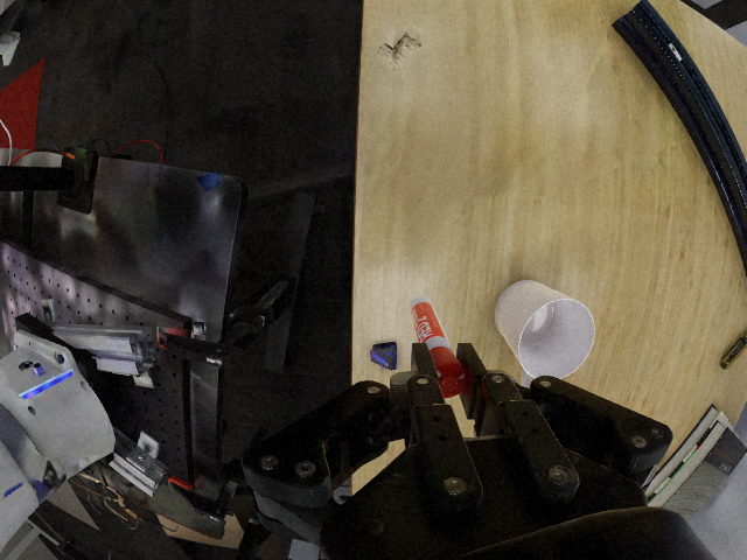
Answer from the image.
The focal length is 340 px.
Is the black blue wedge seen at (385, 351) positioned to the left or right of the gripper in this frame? left
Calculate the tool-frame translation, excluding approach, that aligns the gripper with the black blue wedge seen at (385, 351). left by 2.8 cm, then down by 6.3 cm
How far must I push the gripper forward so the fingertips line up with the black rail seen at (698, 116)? 12.0 cm
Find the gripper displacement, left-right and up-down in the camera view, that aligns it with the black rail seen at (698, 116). right by 33.5 cm, then up by 21.2 cm
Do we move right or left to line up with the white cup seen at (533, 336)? right
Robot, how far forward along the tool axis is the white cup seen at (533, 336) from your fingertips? 14.8 cm
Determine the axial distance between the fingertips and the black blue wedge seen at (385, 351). 15.3 cm
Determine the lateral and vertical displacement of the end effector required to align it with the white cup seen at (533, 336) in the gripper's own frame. right by 12.4 cm, then down by 4.8 cm
